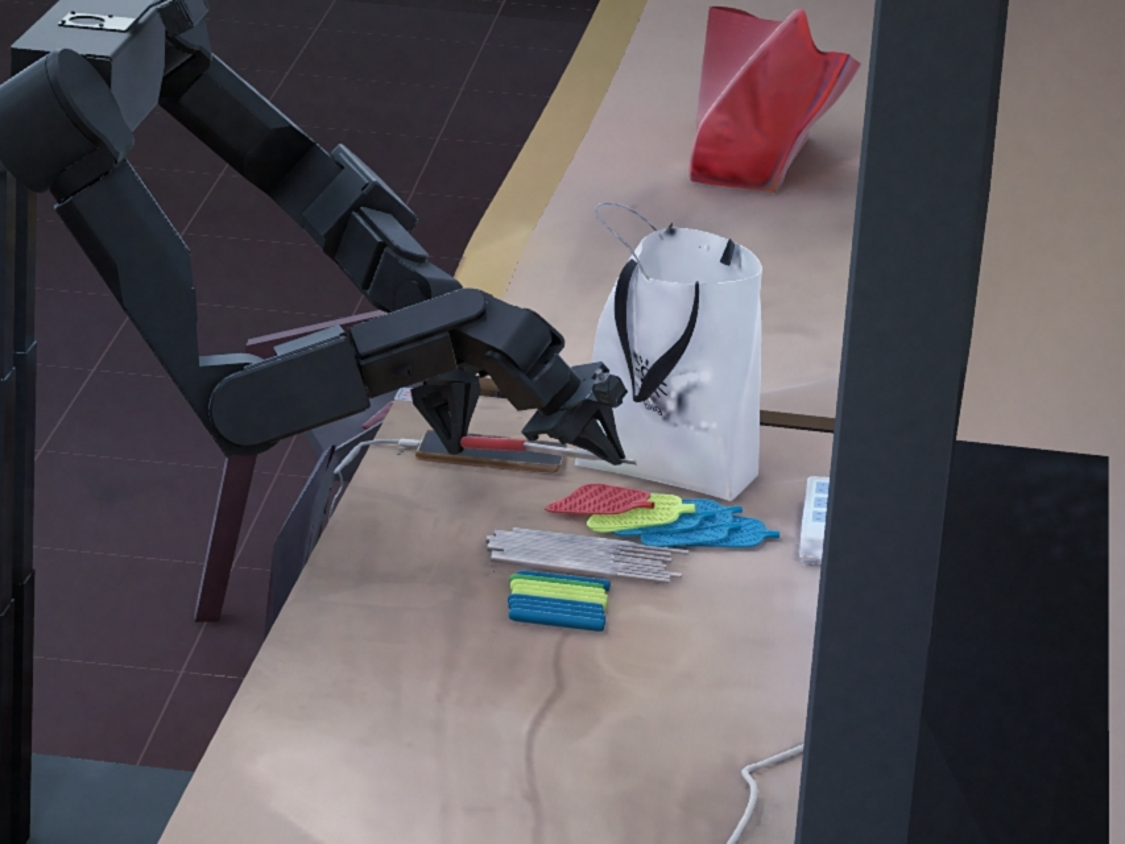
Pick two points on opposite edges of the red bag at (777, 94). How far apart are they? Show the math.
True size ≈ 25.3 cm
Edge pixels: (765, 191), (787, 17)
Apparent size = √((787 - 765)² + (191 - 17)²) = 175 px
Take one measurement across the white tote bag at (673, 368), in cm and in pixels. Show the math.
True size ≈ 31.2 cm
Edge pixels: (665, 483), (685, 228)
Apparent size = √((685 - 665)² + (483 - 228)²) = 256 px
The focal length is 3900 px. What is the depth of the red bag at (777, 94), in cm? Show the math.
Depth = focal length · true size / apparent size = 3900 · 25.3 / 175 = 563.8 cm
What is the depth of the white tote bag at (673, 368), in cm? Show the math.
Depth = focal length · true size / apparent size = 3900 · 31.2 / 256 = 475.3 cm
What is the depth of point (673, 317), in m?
4.43
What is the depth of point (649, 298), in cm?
442.3
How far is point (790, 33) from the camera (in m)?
5.62
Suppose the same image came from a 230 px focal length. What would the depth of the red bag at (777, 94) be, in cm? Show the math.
Depth = focal length · true size / apparent size = 230 · 25.3 / 175 = 33.3 cm
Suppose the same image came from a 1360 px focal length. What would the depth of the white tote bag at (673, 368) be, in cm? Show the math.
Depth = focal length · true size / apparent size = 1360 · 31.2 / 256 = 165.8 cm
